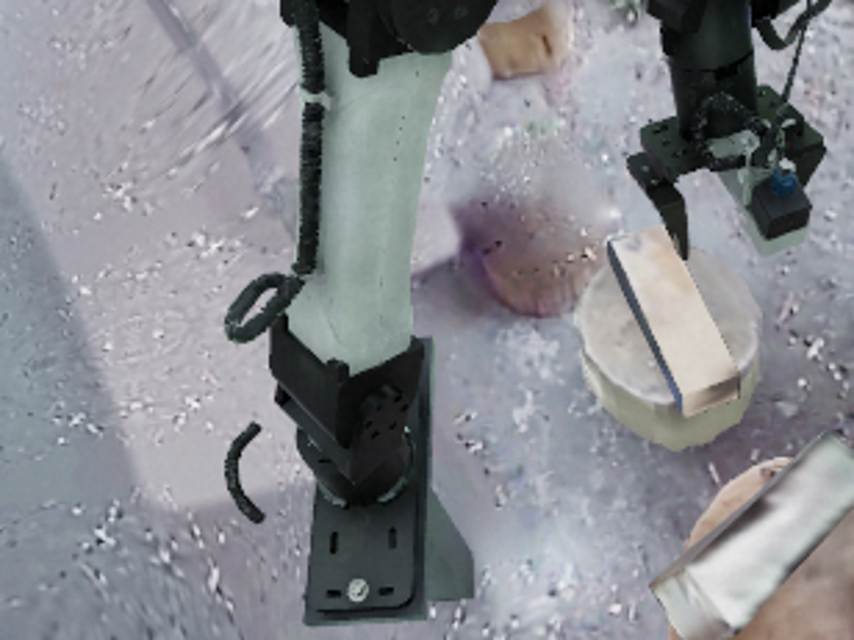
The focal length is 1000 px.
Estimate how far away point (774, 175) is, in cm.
61.4
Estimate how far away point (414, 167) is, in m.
0.50
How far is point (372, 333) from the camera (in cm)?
54.9
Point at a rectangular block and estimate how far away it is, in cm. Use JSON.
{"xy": [652, 272], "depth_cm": 89.9}
